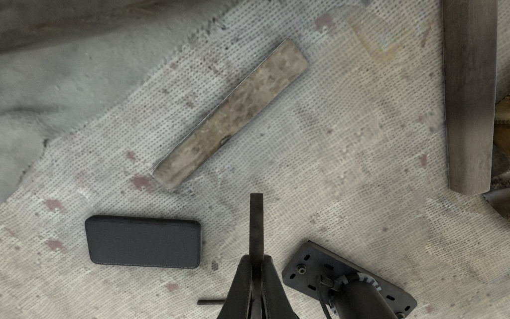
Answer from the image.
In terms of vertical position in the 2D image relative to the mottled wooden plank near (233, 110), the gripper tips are further down.
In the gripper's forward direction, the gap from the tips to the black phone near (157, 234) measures 11.0 cm.
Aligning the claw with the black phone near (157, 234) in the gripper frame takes 12.9 cm left and 9.5 cm down.
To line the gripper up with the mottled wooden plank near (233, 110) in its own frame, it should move 2.5 cm left and 6.1 cm up.
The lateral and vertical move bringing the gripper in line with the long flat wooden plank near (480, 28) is 21.8 cm right and 13.7 cm up.
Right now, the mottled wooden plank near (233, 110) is 15.2 cm from the gripper tips.
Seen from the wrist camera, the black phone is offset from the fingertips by 12.9 cm left.
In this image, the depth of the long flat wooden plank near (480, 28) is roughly 16.9 cm.
